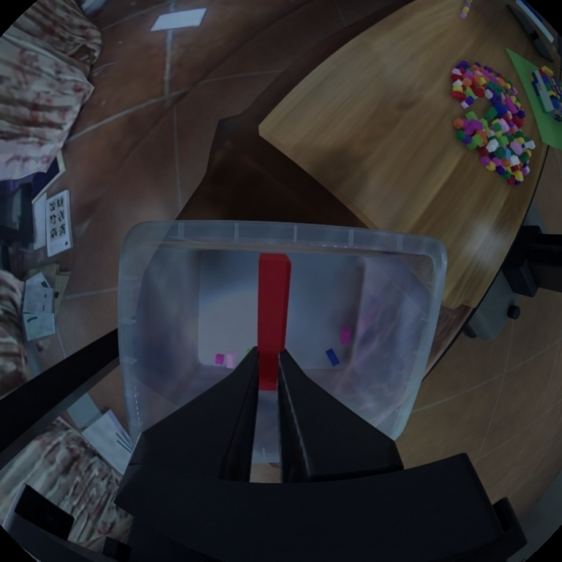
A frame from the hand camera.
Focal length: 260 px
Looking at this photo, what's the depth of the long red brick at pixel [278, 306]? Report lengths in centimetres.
9.5 centimetres
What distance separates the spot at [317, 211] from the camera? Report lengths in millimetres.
244 millimetres
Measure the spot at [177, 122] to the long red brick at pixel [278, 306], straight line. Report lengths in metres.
0.767 metres
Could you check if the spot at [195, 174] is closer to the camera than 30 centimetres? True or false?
False
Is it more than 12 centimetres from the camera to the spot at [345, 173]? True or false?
True
